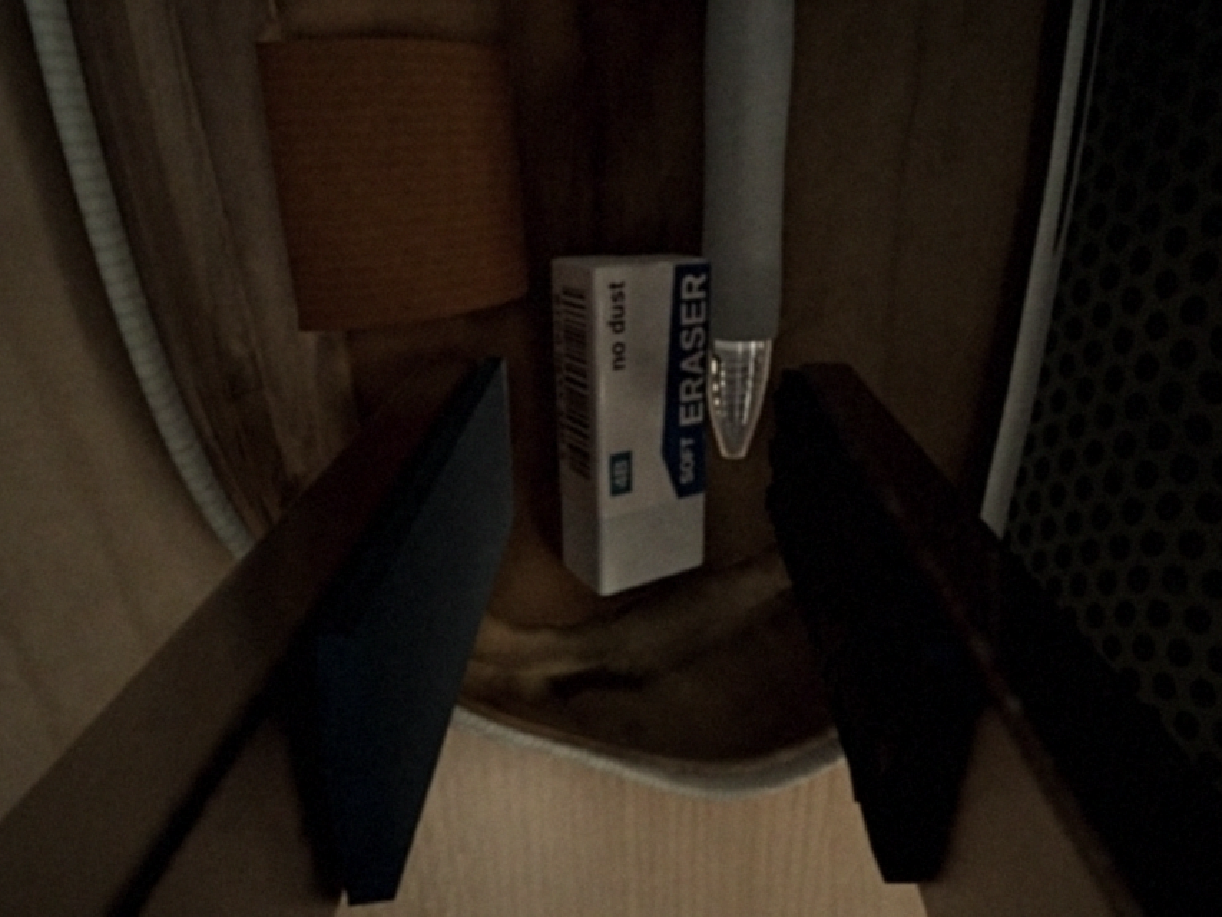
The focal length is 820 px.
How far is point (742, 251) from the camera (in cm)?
10.6
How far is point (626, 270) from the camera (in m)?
0.09
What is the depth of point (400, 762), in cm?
5.3
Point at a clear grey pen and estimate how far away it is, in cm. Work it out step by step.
Pixel: (754, 133)
Edge pixels: (703, 227), (782, 228)
Apparent size = √((782 - 703)² + (228 - 227)²) = 79 px
Real size ≈ 1.0 cm
Distance = focal length × real size / apparent size = 820 × 1.0 / 79 = 10.4 cm
